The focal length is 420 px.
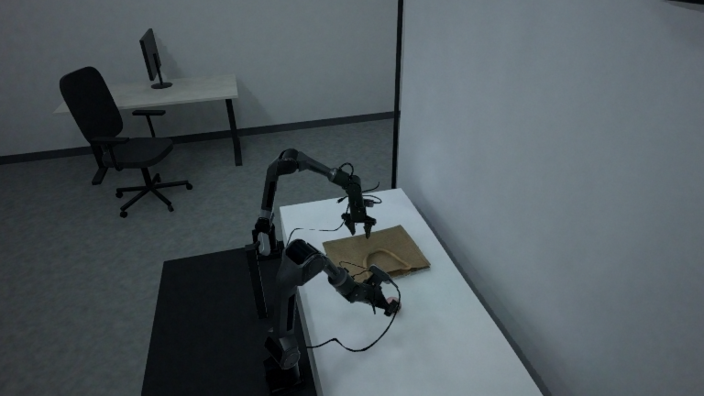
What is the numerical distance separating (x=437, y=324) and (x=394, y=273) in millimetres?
282

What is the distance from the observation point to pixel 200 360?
128.8cm

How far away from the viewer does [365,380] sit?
4.277 ft

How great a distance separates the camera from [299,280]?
3.380 ft

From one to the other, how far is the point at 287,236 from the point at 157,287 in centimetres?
131.6

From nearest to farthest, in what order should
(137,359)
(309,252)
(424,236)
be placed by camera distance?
(309,252) < (424,236) < (137,359)

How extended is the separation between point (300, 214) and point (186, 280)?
0.673 meters

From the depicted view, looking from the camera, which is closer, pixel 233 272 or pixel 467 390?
pixel 467 390

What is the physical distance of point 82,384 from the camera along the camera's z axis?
7.043 ft

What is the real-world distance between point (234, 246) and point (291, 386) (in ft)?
6.706

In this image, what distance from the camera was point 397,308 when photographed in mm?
1327

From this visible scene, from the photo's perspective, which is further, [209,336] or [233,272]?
[233,272]

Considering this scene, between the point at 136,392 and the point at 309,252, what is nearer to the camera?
the point at 309,252

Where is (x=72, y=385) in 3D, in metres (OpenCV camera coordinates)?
(-1.419, 0.953, 2.143)

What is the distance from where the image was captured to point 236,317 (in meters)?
1.433

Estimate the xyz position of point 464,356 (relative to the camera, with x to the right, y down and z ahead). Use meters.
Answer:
(0.366, 0.516, 1.374)

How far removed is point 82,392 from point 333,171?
176.8 cm

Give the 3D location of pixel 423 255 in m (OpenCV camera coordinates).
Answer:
(0.310, 0.247, 1.815)

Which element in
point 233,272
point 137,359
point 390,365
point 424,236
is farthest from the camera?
point 137,359

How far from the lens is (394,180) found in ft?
8.834

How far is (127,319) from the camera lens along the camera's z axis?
8.247 ft

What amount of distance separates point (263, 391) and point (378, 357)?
38.2 centimetres

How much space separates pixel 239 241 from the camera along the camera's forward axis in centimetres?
314.7
